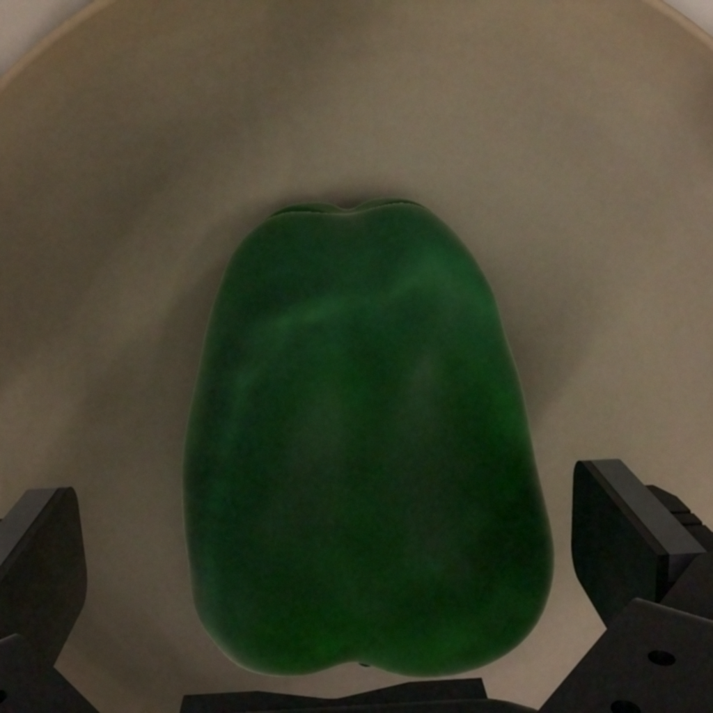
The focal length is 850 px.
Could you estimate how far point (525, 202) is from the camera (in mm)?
198

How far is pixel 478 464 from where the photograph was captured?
0.487 feet

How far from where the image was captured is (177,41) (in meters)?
0.177

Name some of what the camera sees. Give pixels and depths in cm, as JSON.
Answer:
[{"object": "green pepper", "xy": [416, 445], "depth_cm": 14.7}]

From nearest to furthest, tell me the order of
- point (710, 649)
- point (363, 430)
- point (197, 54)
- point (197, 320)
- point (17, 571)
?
point (710, 649) < point (17, 571) < point (363, 430) < point (197, 54) < point (197, 320)

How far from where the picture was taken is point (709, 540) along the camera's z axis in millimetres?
122

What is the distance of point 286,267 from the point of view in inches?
5.89

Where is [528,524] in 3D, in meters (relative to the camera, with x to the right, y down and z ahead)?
(0.031, 0.030, 0.153)

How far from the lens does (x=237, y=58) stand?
0.184 metres

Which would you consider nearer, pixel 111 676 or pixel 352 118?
pixel 352 118

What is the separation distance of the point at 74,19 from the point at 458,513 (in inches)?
4.60

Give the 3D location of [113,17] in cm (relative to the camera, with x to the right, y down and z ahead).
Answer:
(-4.7, -6.6, 16.5)

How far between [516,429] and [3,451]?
127 millimetres

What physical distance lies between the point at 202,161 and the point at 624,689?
0.151 m

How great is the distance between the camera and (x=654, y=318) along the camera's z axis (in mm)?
207

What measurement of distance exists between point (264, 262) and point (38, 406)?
0.282ft

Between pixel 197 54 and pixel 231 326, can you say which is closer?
pixel 231 326

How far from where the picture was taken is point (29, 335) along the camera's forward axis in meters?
0.200
